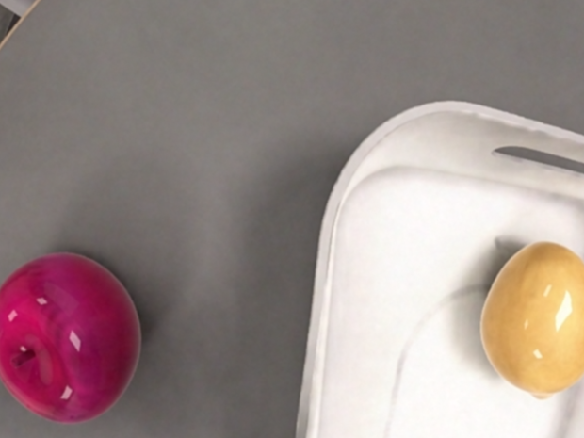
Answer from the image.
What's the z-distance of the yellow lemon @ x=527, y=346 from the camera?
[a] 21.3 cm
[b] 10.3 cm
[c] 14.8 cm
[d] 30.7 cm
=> c
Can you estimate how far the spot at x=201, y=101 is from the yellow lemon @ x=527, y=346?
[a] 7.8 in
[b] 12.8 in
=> a
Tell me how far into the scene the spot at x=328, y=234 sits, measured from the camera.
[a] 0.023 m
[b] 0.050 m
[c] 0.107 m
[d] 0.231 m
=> c
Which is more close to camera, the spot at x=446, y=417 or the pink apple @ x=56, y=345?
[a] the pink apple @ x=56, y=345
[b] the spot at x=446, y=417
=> a
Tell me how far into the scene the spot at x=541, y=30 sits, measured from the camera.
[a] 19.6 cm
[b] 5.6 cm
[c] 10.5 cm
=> a
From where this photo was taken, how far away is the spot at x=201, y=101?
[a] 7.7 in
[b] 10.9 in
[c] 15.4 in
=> a
